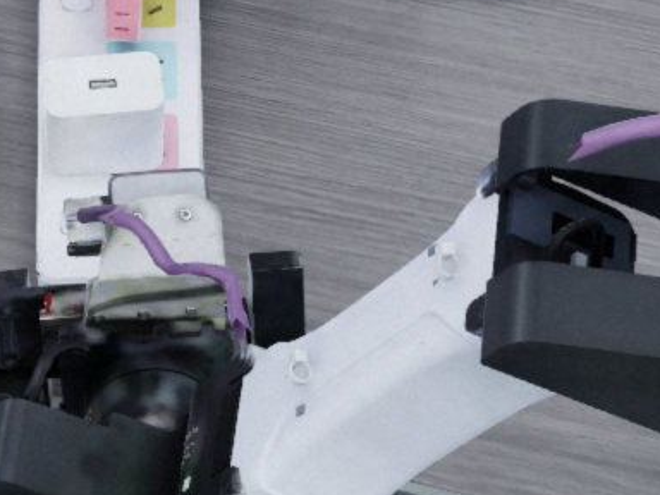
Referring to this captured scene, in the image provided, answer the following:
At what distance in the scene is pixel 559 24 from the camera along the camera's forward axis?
1.406 meters

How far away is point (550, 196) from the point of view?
918 mm

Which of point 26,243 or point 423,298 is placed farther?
point 26,243

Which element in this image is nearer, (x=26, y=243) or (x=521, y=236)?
(x=521, y=236)

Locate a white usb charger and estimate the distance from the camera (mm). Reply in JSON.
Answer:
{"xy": [114, 105], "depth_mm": 1263}

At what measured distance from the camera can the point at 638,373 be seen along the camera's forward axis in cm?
87.2

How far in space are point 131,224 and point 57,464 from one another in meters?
0.098

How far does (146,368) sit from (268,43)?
0.898 feet

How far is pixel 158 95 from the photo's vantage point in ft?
4.159

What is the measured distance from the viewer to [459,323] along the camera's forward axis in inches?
35.64

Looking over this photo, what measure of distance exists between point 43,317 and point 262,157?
219 millimetres

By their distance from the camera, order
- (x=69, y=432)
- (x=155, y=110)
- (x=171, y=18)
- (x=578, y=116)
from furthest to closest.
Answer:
1. (x=171, y=18)
2. (x=155, y=110)
3. (x=69, y=432)
4. (x=578, y=116)

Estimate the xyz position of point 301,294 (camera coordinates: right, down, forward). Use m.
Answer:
(-0.012, 0.020, 1.194)

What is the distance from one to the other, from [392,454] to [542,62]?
0.443 metres

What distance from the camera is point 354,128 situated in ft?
4.487

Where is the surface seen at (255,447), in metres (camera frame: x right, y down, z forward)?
(-0.027, 0.073, 1.017)

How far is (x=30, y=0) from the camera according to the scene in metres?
1.391

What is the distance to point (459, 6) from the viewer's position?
1.408m
